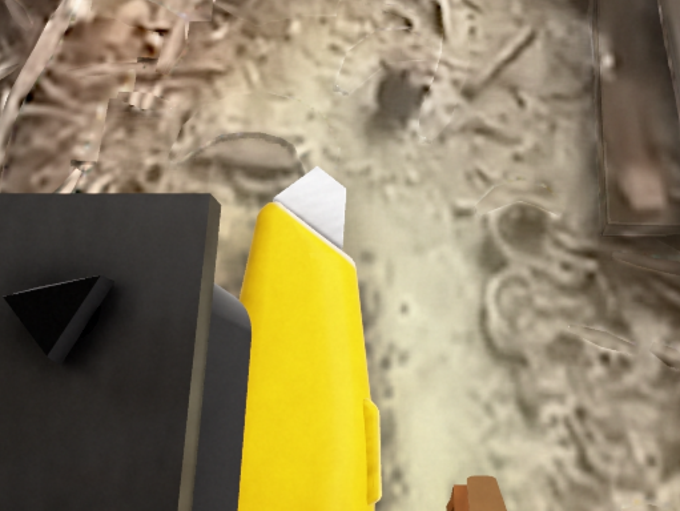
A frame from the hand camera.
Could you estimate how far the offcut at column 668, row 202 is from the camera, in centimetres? 14.3 centimetres
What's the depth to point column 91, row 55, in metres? 0.167 metres
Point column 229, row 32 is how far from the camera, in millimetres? 171 millimetres
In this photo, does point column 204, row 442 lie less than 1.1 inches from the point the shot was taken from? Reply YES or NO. NO
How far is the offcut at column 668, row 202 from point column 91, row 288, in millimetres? 133 millimetres
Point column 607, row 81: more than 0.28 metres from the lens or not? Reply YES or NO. NO
